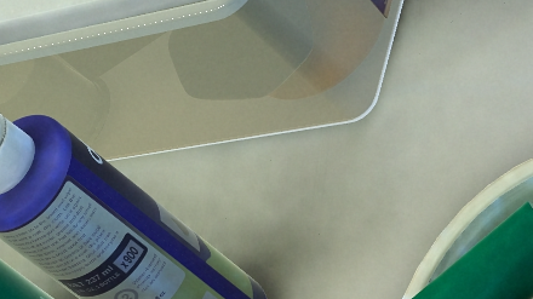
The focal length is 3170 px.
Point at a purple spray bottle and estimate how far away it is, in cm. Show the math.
Pixel: (80, 231)
Edge pixels: (74, 295), (152, 198)
Span in the image = √((152 - 74)² + (295 - 198)²) = 124 px
Physical span ≈ 5.0 cm
Depth = focal length · physical span / span in the image = 3170 · 5.0 / 124 = 127.8 cm
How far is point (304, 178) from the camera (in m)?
1.339
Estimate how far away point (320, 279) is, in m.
1.300
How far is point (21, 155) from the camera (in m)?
1.224
